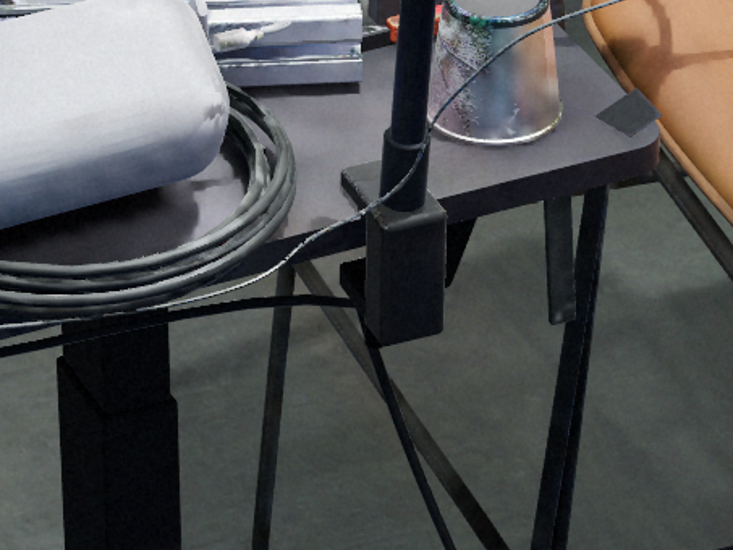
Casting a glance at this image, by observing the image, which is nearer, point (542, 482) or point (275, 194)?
point (275, 194)

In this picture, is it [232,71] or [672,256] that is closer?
[232,71]

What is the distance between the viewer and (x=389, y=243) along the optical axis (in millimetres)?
2304

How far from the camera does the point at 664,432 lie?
349.7cm

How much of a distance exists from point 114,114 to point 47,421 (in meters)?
1.28

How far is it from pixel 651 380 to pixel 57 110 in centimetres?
136.7

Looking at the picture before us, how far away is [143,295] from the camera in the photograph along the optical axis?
2.25 meters

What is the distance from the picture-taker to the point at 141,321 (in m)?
2.57

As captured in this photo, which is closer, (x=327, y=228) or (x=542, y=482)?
(x=327, y=228)

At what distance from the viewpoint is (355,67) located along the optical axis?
2418mm

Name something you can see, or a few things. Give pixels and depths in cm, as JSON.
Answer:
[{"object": "white rounded box", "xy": [76, 143], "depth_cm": 224.5}]

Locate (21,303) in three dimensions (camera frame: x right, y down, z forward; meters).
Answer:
(-0.165, 0.014, 2.245)

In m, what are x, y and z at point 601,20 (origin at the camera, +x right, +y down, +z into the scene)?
(0.129, -0.140, 2.575)

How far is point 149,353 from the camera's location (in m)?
2.66

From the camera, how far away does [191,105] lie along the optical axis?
2267mm

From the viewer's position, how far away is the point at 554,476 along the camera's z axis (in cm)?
277.2

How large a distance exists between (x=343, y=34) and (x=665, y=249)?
1327mm

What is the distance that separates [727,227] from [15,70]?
155.0 centimetres
